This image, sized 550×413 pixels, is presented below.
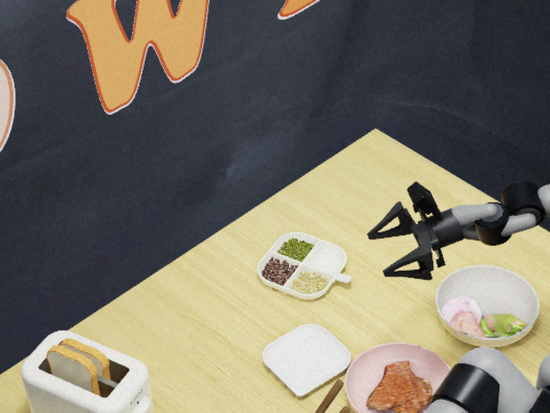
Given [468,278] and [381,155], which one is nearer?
[468,278]

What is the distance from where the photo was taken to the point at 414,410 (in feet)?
7.382

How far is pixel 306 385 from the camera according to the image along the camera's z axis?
7.605 ft

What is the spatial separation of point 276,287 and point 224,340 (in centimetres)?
15.9

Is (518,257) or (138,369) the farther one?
(518,257)

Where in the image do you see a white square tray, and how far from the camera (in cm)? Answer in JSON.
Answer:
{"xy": [302, 360], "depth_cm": 236.3}

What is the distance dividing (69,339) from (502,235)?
750mm

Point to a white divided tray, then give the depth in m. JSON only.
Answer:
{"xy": [326, 262], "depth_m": 2.554}

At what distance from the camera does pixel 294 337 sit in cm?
240.3

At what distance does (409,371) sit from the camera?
231.8 cm

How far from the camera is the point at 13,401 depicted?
2.315 m

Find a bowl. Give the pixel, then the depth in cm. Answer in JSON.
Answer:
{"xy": [497, 284], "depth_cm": 249.3}

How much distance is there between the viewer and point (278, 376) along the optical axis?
2.321 m

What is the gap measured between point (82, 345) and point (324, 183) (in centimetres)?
78.2

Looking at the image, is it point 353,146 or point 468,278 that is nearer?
point 468,278

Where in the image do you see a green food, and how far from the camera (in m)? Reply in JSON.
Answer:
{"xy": [504, 327], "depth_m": 2.401}

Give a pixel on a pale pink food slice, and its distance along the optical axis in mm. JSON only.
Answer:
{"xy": [451, 314], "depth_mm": 2431}

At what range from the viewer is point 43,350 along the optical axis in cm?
218.8

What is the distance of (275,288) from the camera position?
8.232 ft

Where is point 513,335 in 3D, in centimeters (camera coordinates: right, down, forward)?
(44.2, 23.8, 235.2)

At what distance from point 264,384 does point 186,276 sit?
32.6 centimetres

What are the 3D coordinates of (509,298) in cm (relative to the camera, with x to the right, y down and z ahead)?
(45.5, 18.0, 246.6)
